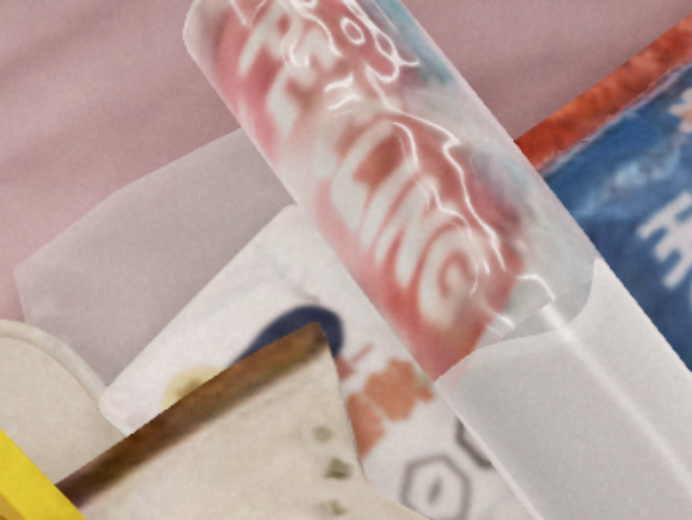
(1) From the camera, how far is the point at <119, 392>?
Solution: 450 mm
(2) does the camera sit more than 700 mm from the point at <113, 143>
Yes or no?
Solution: No
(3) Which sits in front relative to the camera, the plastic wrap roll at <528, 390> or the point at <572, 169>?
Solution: The plastic wrap roll at <528, 390>
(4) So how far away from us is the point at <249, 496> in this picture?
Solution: 408 mm
